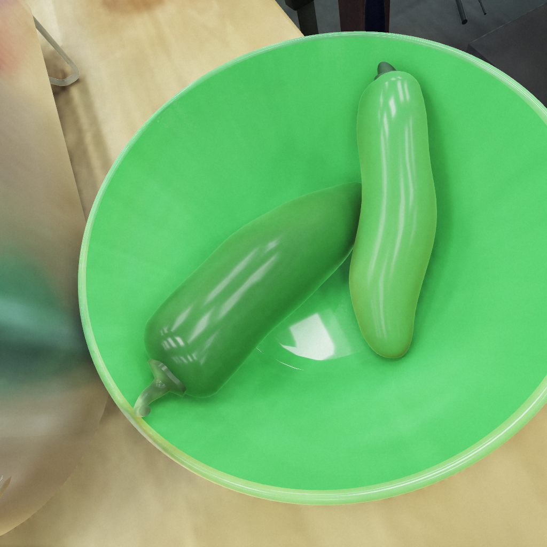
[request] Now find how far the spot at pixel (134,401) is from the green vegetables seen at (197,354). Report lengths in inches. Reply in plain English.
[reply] The distance from the green vegetables seen at (197,354) to the spot at pixel (134,401) is 0.9 in.
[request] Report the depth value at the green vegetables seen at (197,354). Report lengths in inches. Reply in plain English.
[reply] The z-distance from the camera to the green vegetables seen at (197,354) is 4.0 in.
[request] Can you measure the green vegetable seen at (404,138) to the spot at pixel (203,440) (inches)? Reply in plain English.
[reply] Straight-line distance, the green vegetable seen at (404,138) to the spot at pixel (203,440): 4.6 in.
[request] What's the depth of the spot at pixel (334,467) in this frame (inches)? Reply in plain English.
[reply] Looking through the camera, the spot at pixel (334,467) is about 3.5 in away.
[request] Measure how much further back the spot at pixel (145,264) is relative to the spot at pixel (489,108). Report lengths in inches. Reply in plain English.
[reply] Compared with the spot at pixel (489,108), the spot at pixel (145,264) is farther from the lens by 1.1 in.
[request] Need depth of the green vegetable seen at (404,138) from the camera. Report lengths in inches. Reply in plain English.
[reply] The picture puts the green vegetable seen at (404,138) at a depth of 4.7 in.
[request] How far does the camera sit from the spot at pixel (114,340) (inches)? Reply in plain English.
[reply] Relative to the camera, the spot at pixel (114,340) sits at a depth of 4.6 in.
